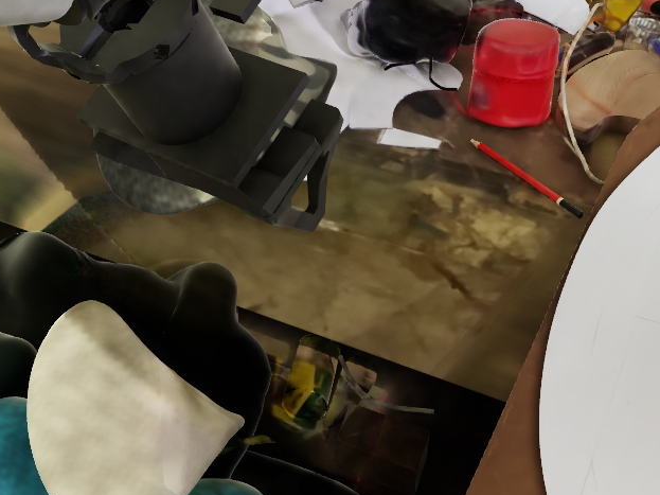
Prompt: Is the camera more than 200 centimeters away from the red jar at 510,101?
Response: nope

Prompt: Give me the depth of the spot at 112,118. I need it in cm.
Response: 48.4

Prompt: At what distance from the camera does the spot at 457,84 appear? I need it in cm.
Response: 102.5

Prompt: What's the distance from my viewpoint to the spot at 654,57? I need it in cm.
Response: 106.1

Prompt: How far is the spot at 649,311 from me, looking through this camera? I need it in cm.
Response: 79.3

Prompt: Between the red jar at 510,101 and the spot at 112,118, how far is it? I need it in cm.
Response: 54.8

